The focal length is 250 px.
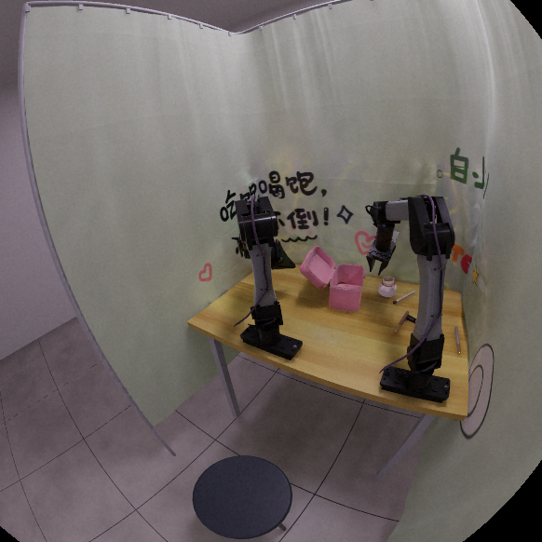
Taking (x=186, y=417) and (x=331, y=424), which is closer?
(x=331, y=424)

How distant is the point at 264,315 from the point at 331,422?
3.044 ft

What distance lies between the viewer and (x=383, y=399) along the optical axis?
0.57 metres

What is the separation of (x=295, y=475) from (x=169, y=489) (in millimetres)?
613

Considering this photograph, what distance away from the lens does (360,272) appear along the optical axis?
1.01 metres

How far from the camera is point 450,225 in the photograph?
45.4 centimetres

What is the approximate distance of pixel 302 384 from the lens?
1474 millimetres

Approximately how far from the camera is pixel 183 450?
3.515 feet

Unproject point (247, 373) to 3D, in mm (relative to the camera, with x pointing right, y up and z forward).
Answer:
(-144, -686, 1585)

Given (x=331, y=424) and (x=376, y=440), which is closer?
(x=376, y=440)

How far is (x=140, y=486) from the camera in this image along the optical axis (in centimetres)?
83.1

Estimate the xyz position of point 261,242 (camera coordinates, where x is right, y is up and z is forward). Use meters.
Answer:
(-0.024, 0.070, 0.623)

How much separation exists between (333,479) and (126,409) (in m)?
1.28

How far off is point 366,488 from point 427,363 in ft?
2.77

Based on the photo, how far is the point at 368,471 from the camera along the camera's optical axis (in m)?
0.90

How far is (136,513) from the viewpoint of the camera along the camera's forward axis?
2.255 feet

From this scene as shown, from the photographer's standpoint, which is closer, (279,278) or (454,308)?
(454,308)
